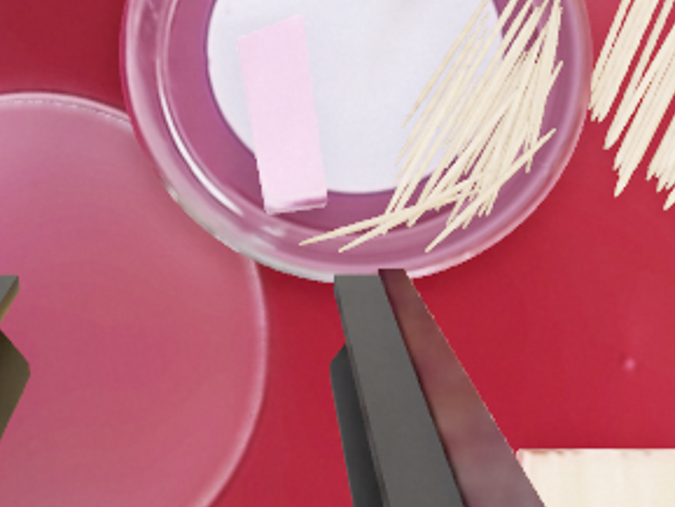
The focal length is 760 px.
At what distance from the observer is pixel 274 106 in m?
0.229

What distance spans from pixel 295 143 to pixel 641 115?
0.364 ft

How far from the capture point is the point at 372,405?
0.314 feet

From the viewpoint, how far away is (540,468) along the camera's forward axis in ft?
0.759

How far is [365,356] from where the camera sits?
10.6 cm

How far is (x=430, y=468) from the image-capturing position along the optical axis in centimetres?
8.6

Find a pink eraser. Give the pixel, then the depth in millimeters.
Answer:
[279, 162], 228 millimeters

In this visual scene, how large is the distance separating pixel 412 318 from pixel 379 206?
128 mm

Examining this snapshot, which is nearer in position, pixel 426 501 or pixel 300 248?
pixel 426 501

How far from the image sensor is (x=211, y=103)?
238mm

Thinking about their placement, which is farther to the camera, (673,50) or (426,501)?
(673,50)

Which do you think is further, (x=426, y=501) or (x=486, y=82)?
(x=486, y=82)

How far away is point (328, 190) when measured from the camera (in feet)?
0.785

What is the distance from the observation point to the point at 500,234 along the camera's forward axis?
0.775 ft

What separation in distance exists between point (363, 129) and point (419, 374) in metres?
0.151

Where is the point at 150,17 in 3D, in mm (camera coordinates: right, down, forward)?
(-61, -77, 237)

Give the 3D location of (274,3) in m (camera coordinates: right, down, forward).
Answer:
(-0.021, -0.082, 0.243)

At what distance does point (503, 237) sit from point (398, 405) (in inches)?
5.84
